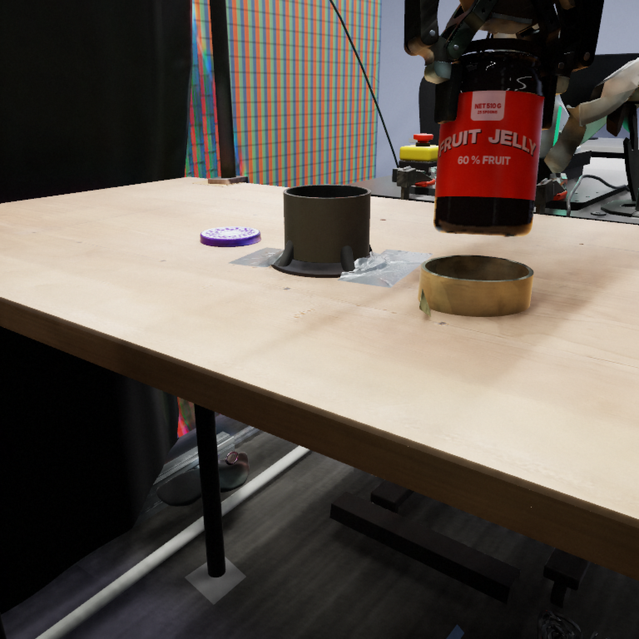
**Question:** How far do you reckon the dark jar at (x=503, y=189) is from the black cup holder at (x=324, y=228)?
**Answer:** 0.17 metres.

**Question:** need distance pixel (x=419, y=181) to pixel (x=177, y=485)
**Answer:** 0.90 metres.

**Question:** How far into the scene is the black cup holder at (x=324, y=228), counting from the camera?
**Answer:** 0.54 metres.

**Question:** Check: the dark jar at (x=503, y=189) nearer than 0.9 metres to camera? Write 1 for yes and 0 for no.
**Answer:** 1

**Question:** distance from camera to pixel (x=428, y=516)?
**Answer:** 1.58 metres.

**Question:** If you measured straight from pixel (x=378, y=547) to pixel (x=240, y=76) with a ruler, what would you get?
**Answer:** 1.19 metres.

